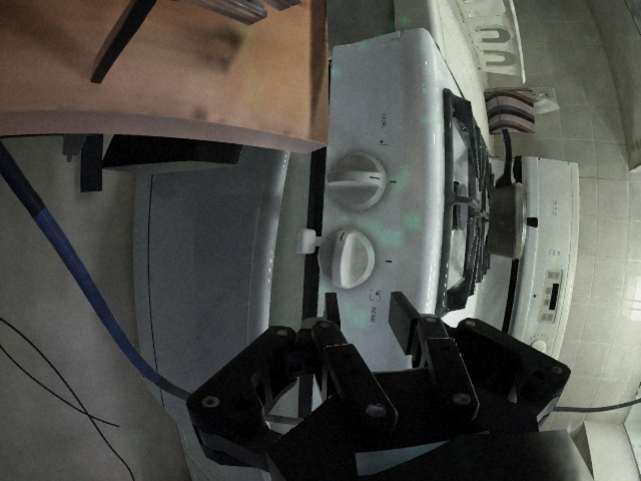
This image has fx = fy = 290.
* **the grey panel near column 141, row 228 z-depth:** 64 cm.
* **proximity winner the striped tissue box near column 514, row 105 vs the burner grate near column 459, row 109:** The burner grate.
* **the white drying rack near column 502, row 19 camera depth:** 35 cm.
